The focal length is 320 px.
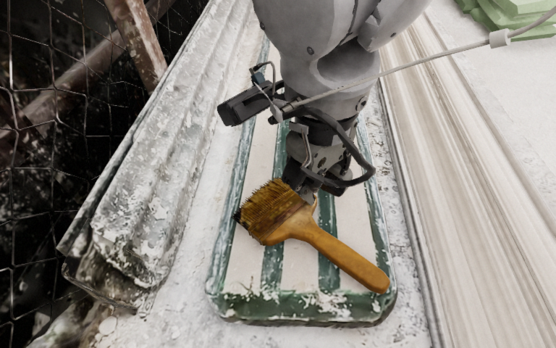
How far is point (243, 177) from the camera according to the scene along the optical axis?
19.88 inches

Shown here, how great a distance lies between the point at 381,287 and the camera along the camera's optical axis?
1.105ft

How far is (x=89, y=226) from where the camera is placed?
1.148 ft

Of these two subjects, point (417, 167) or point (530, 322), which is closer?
point (530, 322)

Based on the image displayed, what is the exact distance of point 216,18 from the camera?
0.809 m

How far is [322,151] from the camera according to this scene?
303 mm

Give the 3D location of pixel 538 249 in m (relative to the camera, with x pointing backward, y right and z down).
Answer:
(-0.349, 0.287, 0.083)

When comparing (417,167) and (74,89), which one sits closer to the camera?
(417,167)

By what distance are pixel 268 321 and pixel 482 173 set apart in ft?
1.140

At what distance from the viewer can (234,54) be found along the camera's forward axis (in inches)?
33.21

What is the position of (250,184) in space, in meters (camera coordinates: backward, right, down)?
(-0.493, -0.042, 0.016)

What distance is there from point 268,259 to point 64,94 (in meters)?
0.578

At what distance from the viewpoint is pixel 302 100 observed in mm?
247

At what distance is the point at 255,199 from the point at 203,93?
0.985 feet

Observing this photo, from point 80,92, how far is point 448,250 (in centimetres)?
77.3

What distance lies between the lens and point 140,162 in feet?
1.441

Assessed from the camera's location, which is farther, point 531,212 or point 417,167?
point 417,167

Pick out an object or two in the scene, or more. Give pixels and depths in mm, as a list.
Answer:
- long grey fluted slab (166, 171): 471 mm
- wide bristle brush (259, 217): 421 mm
